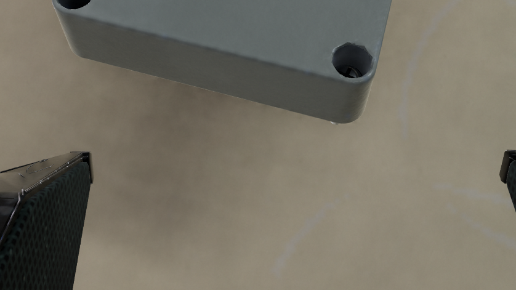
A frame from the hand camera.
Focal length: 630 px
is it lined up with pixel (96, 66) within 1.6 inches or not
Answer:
no
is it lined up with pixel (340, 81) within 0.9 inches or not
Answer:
yes
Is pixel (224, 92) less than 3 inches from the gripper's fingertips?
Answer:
yes
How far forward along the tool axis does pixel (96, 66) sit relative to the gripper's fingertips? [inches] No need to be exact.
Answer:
roughly 4 inches
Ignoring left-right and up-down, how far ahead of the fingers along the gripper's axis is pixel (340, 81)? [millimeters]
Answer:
roughly 28 millimeters
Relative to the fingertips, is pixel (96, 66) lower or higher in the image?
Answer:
higher
